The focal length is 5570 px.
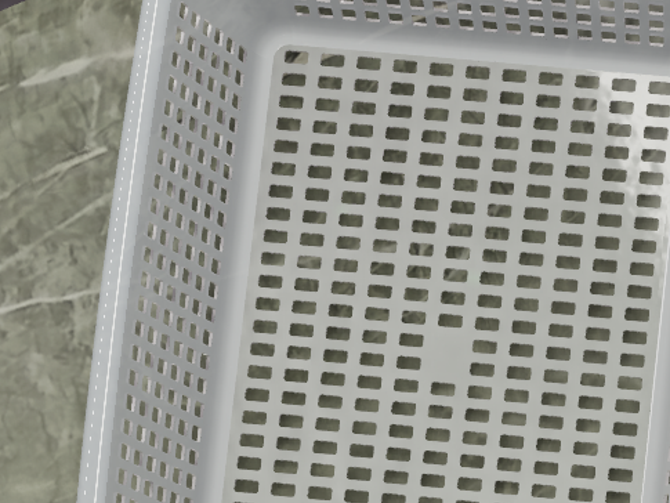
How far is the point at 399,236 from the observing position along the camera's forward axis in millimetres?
2404

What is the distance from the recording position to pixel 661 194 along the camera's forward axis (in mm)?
2395

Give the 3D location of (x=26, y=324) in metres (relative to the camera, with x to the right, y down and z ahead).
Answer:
(-0.134, 0.031, 2.419)

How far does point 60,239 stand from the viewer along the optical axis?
2425 millimetres

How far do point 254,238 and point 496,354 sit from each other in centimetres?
11.7

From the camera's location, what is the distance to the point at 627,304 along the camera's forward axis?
238.7cm

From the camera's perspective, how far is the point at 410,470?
7.815 feet

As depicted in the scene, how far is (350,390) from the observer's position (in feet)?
7.848

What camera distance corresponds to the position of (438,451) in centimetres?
238.3

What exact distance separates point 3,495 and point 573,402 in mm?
250

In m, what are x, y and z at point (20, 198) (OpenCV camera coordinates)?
(-0.137, -0.023, 2.430)

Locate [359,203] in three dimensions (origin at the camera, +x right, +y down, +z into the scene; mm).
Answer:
(11, -21, 2414)

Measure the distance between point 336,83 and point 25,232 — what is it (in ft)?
0.492

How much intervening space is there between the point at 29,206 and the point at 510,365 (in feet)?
0.732

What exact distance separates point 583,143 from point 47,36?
0.792 ft

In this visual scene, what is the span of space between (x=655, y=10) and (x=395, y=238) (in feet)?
0.494

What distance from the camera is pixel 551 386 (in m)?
2.383

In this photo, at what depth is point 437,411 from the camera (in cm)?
239.2
